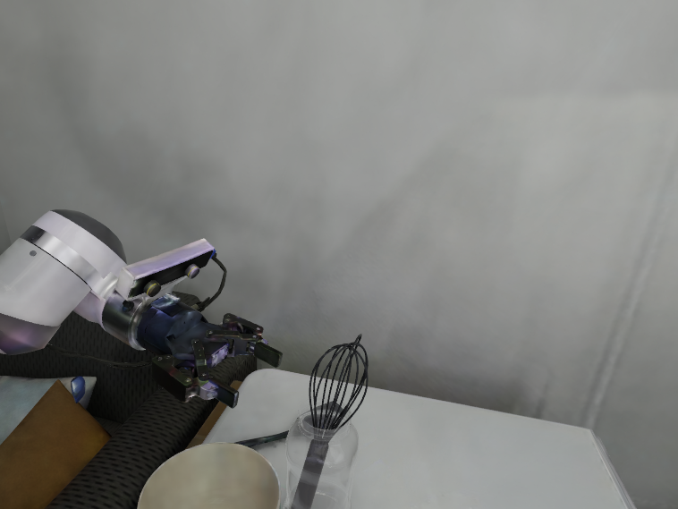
What is the true 3D distance from the black whisk at (362, 381) to point (157, 41) (cm)? 79.9 centimetres
In terms of distance from the camera, by what margin does point (559, 362) exceed the black whisk at (362, 381) (cm)? 45.9 centimetres
Camera-to-point (6, 308) range (cm)? 41.4 centimetres
Need the camera-distance difference: point (264, 48) minus point (256, 344). Give it in cm. 30.4 centimetres
I need the depth offset of point (603, 282) relative to point (628, 9), please. Give it in cm. 12.8 centimetres
Estimate the real-world distance between point (603, 282) and point (628, 9). Give it in cm. 45.0 centimetres
Find out if point (157, 41) is farther than 40 centimetres from the camera yes
